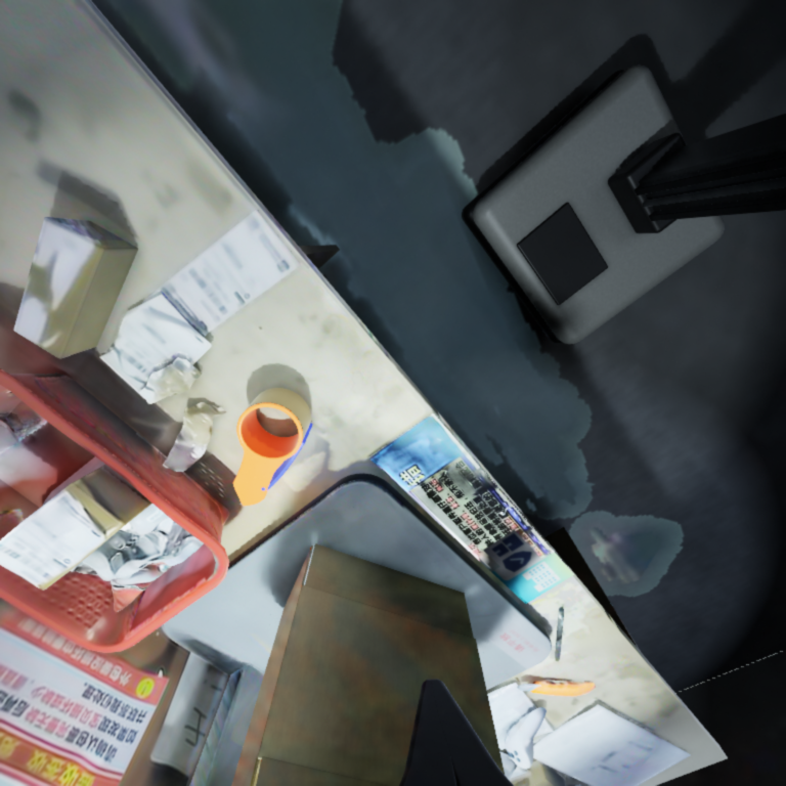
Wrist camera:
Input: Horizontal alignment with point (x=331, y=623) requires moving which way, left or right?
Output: left
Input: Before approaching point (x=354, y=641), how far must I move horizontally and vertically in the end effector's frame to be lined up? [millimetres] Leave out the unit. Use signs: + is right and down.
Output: -56, 257
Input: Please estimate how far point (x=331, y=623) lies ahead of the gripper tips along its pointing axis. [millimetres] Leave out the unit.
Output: 355
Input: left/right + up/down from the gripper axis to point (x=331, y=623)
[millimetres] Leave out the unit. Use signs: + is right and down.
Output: -86, 240
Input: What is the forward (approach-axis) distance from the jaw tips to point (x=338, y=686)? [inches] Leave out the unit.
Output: 11.6
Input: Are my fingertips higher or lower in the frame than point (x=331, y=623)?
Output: lower
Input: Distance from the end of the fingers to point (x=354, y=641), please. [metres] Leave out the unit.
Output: 0.435
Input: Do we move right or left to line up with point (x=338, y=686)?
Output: left
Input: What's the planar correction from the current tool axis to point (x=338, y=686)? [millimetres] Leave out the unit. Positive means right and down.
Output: -68, 267
